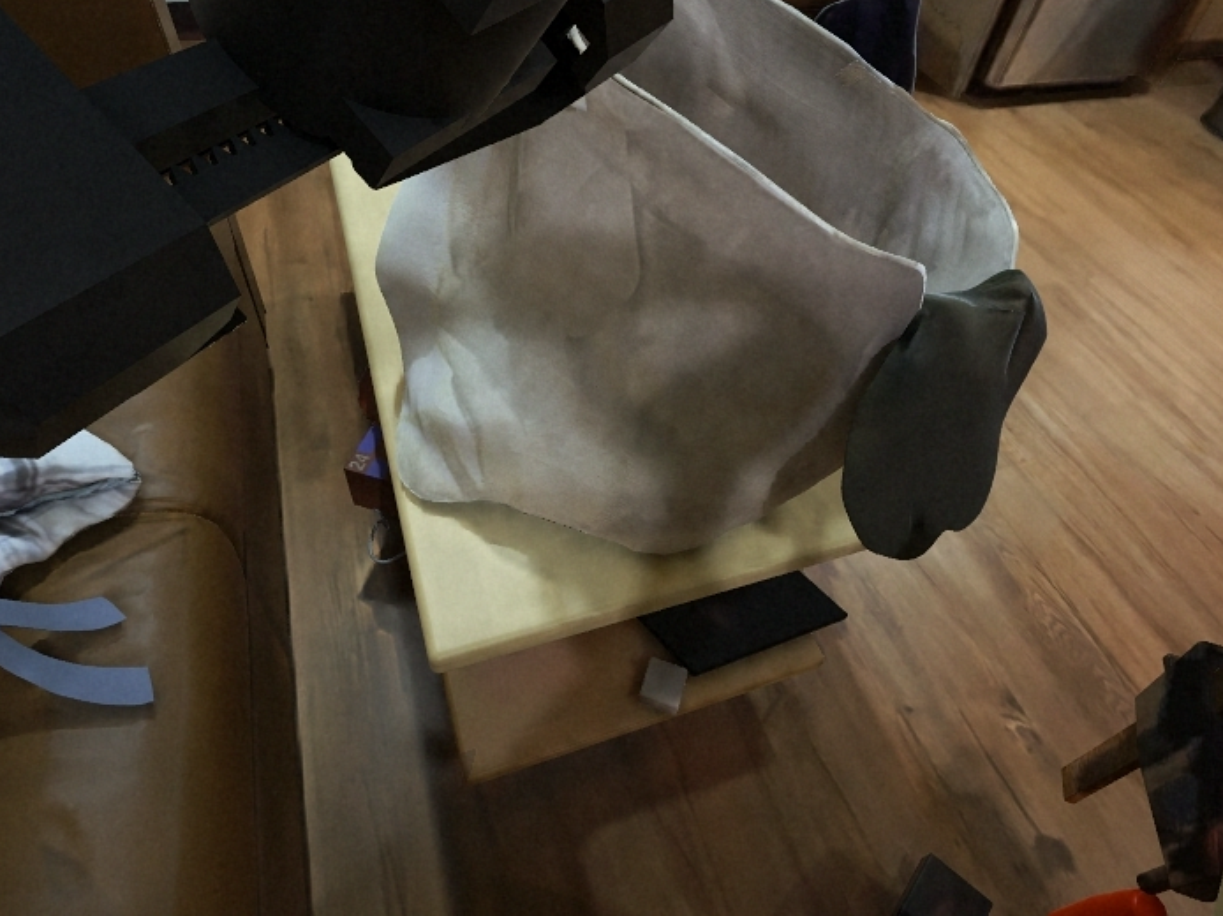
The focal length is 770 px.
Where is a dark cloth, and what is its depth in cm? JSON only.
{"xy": [956, 376], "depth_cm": 49.6}
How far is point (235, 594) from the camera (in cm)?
71.4
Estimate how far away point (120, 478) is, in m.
0.673
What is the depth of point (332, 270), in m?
1.603
